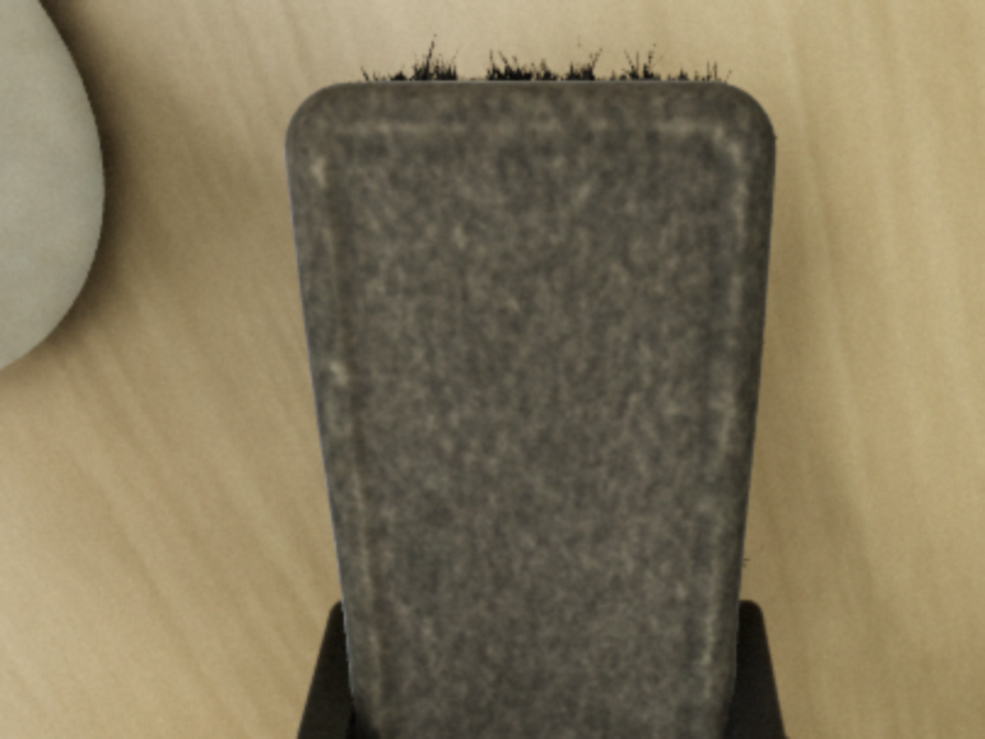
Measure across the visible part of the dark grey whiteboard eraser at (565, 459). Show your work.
Actual span ≈ 4.7 cm
Opposite edges: (322, 459), (752, 459)
Span in pixels = 752 - 322 = 430 px
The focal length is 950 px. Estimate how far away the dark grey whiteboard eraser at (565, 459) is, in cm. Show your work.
Distance = focal length · actual span / span in pixels = 950 · 4.7 / 430 = 10.4 cm
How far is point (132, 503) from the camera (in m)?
0.198
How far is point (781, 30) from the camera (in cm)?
16.4
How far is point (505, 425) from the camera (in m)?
0.104
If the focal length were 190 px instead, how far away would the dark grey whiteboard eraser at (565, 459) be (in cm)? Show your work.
Distance = focal length · actual span / span in pixels = 190 · 4.7 / 430 = 2.1 cm
